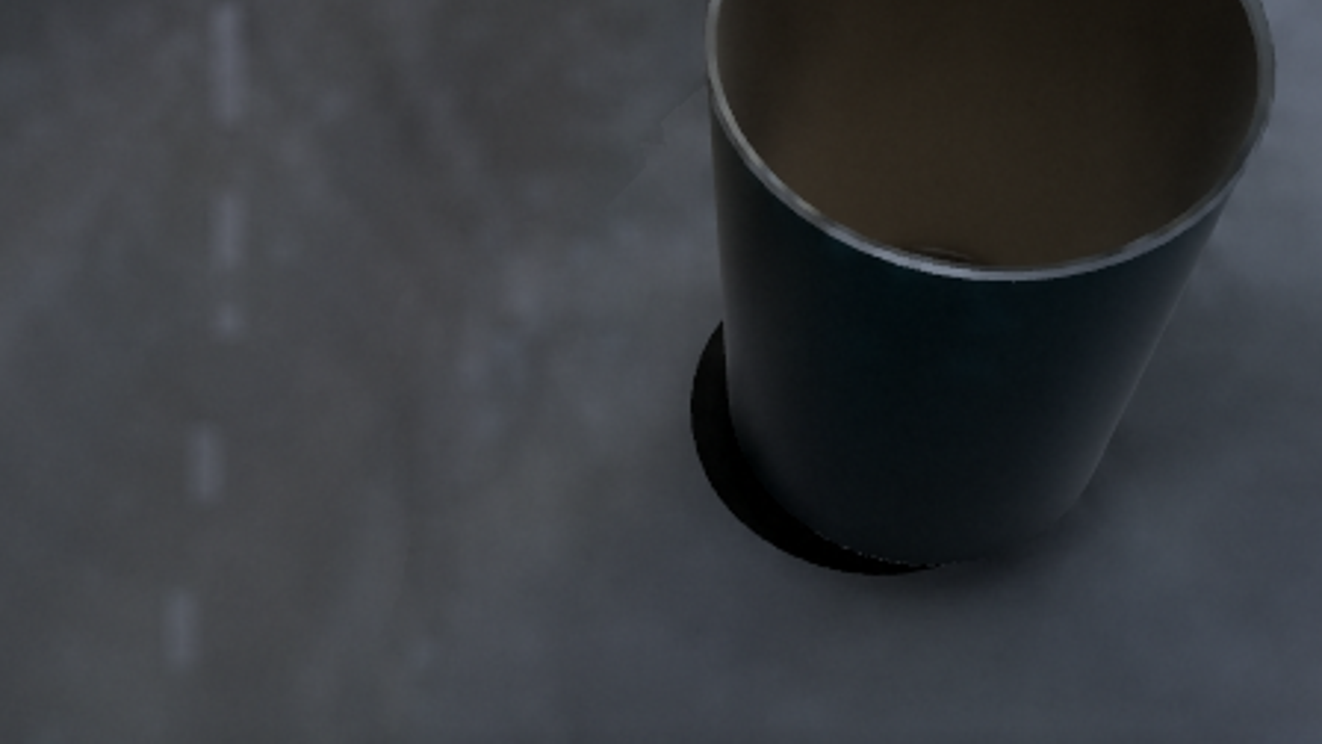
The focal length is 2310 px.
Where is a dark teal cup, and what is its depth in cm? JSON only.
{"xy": [939, 4], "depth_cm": 35.5}
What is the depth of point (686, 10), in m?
0.414
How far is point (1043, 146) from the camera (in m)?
0.371
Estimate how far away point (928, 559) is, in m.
0.369
